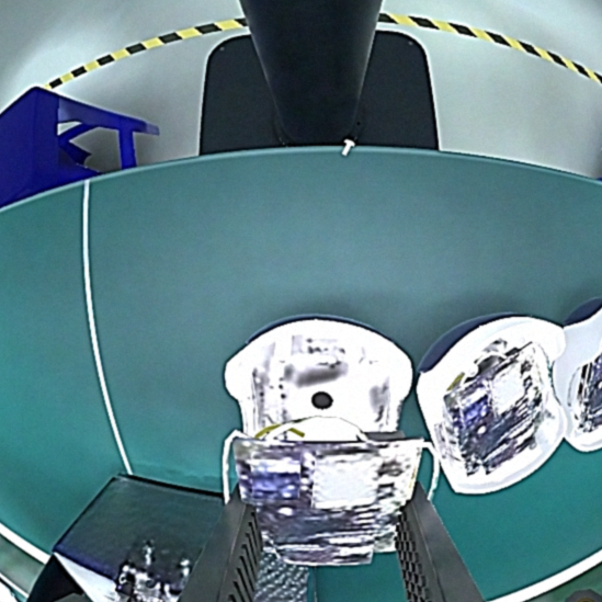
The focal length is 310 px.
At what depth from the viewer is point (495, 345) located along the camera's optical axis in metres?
0.132

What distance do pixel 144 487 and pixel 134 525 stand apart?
34 mm

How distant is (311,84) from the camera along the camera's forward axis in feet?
1.064

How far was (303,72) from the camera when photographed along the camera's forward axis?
29.6 cm

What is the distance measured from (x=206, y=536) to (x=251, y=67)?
797mm

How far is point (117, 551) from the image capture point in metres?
0.100

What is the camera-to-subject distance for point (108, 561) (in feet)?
0.300

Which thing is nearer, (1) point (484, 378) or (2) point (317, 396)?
(1) point (484, 378)

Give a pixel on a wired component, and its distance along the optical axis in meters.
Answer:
[361,513], 0.077 meters

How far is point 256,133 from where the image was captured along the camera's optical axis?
23.49 inches

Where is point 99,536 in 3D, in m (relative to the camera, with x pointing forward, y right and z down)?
(0.105, -0.108, 0.122)

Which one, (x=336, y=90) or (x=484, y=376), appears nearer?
(x=484, y=376)

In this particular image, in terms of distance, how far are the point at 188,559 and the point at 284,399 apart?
9.7 cm

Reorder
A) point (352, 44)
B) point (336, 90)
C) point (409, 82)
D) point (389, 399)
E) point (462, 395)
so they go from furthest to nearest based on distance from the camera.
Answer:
1. point (409, 82)
2. point (336, 90)
3. point (352, 44)
4. point (389, 399)
5. point (462, 395)

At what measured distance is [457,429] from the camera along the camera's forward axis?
112 millimetres

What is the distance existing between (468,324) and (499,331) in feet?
0.071

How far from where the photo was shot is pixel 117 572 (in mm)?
87

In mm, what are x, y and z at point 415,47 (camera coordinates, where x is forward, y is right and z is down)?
(530, 259, -606)

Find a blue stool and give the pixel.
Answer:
(20, 154)
